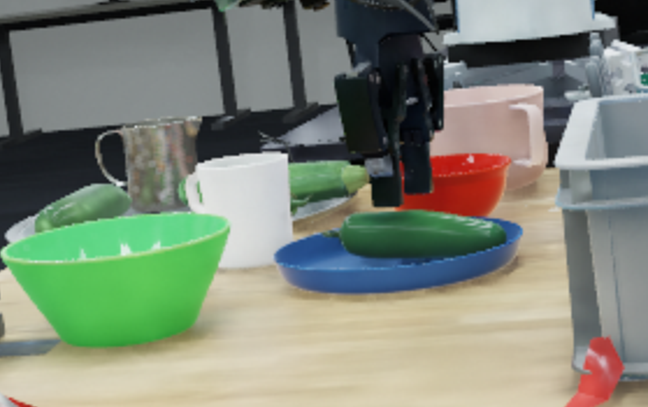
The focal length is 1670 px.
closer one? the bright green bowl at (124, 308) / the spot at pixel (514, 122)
The bright green bowl at (124, 308).
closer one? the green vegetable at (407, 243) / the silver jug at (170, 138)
The green vegetable.
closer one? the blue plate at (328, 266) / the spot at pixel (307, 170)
The blue plate at (328, 266).
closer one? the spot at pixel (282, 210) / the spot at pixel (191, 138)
The spot at pixel (282, 210).
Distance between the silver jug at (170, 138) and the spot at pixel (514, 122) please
1.1 feet.
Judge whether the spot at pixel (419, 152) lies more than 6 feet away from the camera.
Nope.
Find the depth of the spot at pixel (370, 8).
3.9 feet.
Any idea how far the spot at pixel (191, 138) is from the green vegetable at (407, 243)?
1.5 feet.
